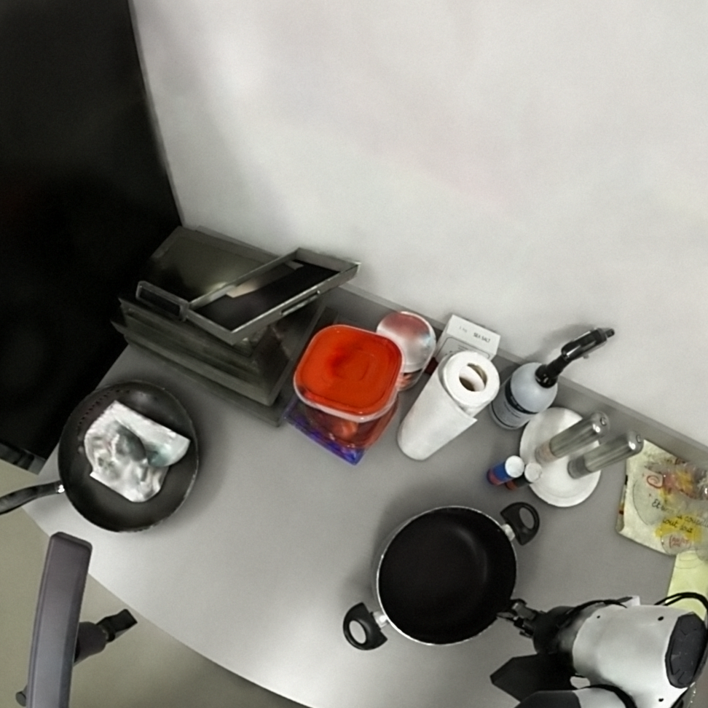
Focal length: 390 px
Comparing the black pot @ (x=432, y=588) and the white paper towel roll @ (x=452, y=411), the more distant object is the black pot.
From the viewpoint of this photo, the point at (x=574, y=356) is 0.563 m away.
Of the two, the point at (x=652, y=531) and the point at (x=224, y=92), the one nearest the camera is the point at (x=224, y=92).
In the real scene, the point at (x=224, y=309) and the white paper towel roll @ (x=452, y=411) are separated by 0.437 m, point to point.
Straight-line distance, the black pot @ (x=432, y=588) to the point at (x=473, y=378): 0.404 m.
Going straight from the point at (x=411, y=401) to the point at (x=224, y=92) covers 0.689 m.
